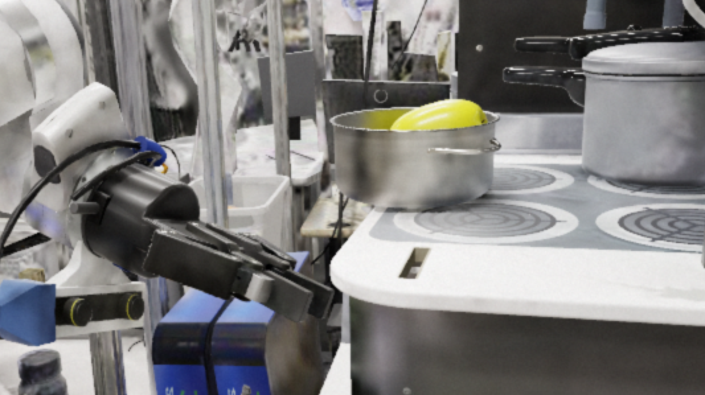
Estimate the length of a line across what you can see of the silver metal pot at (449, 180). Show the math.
True size ≈ 11.1 cm
Opposite edges: (334, 161), (494, 153)
Size in the image = sqrt((494 - 334)^2 + (161 - 153)^2) = 160 px
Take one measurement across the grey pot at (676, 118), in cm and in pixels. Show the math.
True size ≈ 7.9 cm
Opposite edges: (607, 180), (611, 74)
Size in the image = sqrt((611 - 607)^2 + (180 - 74)^2) = 106 px
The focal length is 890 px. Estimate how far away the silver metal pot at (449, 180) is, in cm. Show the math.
Distance = focal length * true size / size in the image = 890 * 11.1 / 160 = 61.7 cm
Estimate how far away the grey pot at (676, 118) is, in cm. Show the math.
Distance = focal length * true size / size in the image = 890 * 7.9 / 106 = 66.3 cm
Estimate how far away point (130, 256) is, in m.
0.613
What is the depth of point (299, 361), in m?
1.702
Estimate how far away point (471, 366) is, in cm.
51.3
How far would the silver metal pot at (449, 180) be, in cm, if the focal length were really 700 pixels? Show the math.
Distance = focal length * true size / size in the image = 700 * 11.1 / 160 = 48.6 cm
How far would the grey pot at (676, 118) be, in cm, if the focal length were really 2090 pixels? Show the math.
Distance = focal length * true size / size in the image = 2090 * 7.9 / 106 = 155.8 cm
